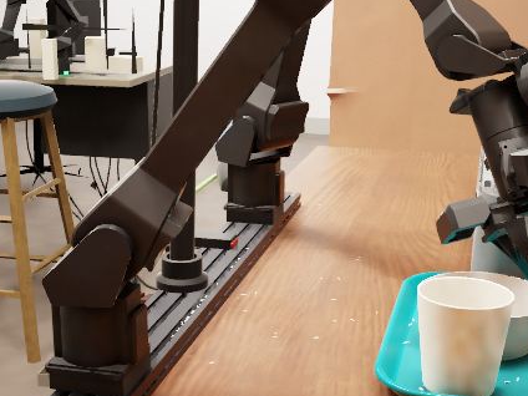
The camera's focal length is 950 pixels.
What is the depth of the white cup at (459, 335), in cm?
73.2
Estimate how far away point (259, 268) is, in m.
1.085
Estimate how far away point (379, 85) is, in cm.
170.7
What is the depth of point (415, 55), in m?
1.679
